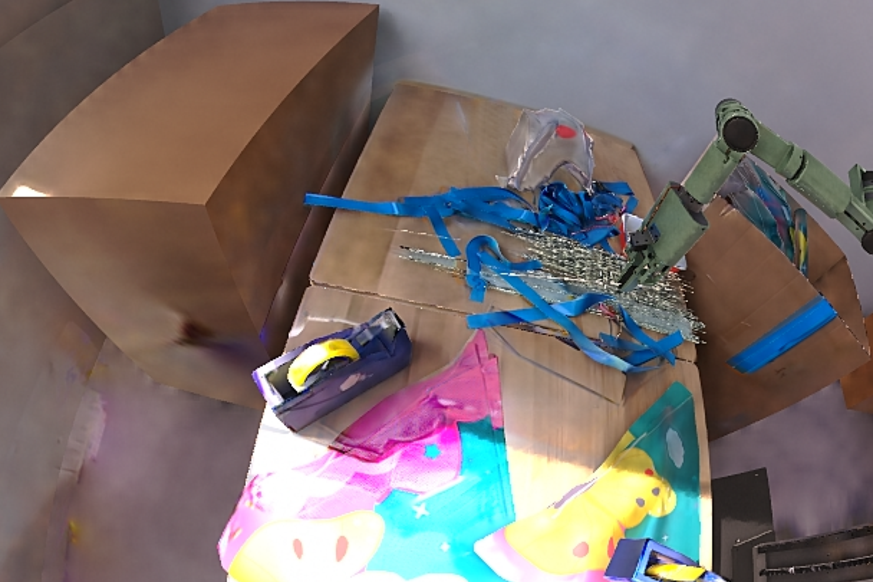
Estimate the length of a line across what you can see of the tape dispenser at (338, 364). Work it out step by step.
Physical size ≈ 20.0 cm
Edges: (269, 405), (406, 325)
Size in pixels = √((406 - 269)² + (405 - 325)²) = 159 px
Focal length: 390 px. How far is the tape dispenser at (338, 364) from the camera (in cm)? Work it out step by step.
Distance from the camera = focal length × physical size / size in pixels = 390 × 20.0 / 159 = 49.1 cm
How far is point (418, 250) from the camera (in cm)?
66.6
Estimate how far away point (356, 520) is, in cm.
45.3
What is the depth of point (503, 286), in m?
0.667
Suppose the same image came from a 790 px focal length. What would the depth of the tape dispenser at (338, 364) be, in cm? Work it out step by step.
Distance from the camera = focal length × physical size / size in pixels = 790 × 20.0 / 159 = 99.4 cm
